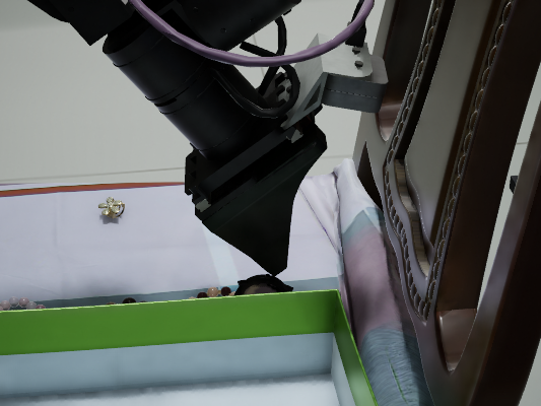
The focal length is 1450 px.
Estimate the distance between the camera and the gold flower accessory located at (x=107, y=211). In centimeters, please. 116
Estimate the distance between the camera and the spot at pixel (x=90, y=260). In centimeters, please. 112
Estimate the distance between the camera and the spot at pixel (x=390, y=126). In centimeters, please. 113
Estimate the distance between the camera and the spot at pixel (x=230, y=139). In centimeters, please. 96
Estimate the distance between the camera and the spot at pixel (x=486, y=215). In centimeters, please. 90
